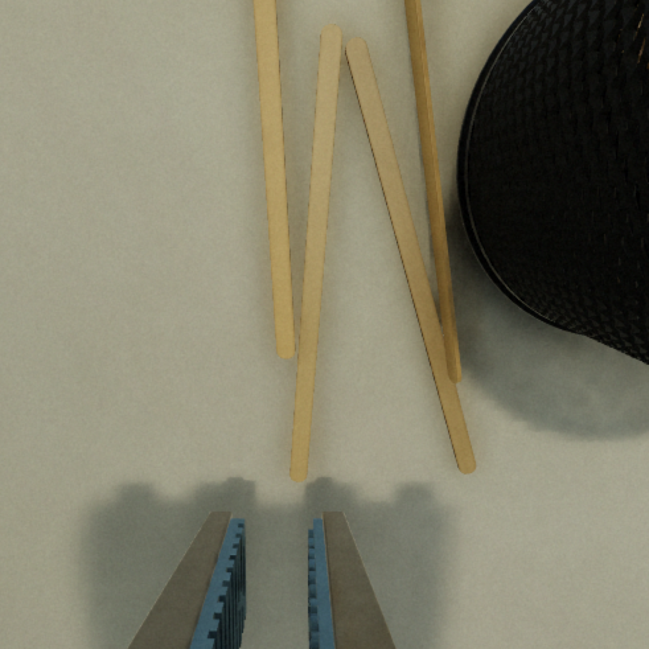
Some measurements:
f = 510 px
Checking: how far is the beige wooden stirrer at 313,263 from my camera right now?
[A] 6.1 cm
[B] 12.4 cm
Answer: B
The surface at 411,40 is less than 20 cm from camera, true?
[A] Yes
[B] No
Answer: A
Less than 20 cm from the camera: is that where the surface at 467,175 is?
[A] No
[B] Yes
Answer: B
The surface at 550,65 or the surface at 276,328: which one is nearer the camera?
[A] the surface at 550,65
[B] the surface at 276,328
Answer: A
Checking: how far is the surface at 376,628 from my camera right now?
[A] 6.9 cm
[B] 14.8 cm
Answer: A
